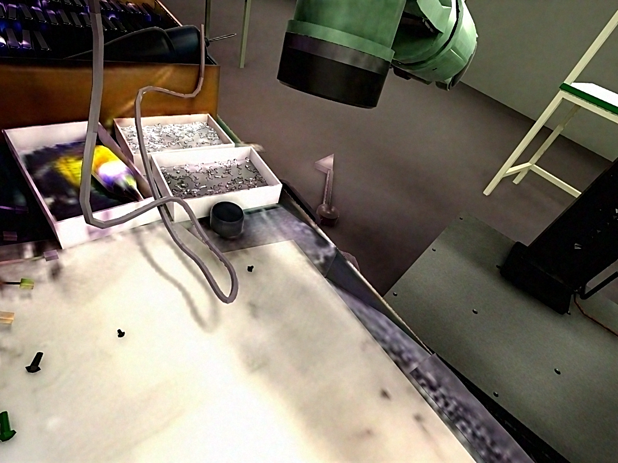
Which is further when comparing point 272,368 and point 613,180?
point 613,180

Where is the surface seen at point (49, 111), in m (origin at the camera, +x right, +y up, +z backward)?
(-0.242, 0.112, -0.304)

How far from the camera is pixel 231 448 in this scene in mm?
178

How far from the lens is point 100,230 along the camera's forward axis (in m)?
0.251

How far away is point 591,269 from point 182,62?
0.941 m

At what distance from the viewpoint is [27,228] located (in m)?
0.247

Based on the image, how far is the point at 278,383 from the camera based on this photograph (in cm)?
20.9

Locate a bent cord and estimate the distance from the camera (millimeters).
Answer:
(99, 87), 145 millimeters

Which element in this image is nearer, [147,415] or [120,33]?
[147,415]

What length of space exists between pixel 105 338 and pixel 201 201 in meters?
0.129

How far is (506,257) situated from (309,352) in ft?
2.952

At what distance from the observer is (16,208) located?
0.221 meters

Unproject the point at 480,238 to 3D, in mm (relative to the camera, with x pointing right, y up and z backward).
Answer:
(510, -19, -972)

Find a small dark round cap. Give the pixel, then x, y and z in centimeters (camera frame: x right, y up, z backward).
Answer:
(230, 222), at (-6.7, 0.8, -27.9)

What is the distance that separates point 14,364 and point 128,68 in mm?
268

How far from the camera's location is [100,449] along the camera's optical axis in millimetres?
164

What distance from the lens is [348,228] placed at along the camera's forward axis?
1439mm

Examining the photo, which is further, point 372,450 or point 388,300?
point 388,300

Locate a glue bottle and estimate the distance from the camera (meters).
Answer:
[116,177], 0.269 meters

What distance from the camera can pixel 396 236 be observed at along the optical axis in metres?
1.489
